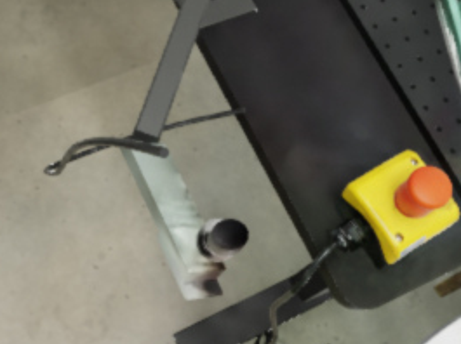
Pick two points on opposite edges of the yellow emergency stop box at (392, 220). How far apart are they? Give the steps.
True size ≈ 7.7 cm
Opposite edges: (362, 175), (412, 249)
Size in pixels = √((412 - 362)² + (249 - 175)²) = 89 px
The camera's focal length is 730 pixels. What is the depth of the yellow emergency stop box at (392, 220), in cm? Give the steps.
Depth = focal length · true size / size in pixels = 730 · 7.7 / 89 = 63.2 cm
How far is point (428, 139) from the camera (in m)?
0.729
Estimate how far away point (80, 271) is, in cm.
147.9
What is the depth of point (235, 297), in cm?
151.2
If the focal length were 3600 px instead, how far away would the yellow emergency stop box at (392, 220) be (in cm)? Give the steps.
Depth = focal length · true size / size in pixels = 3600 · 7.7 / 89 = 311.5 cm
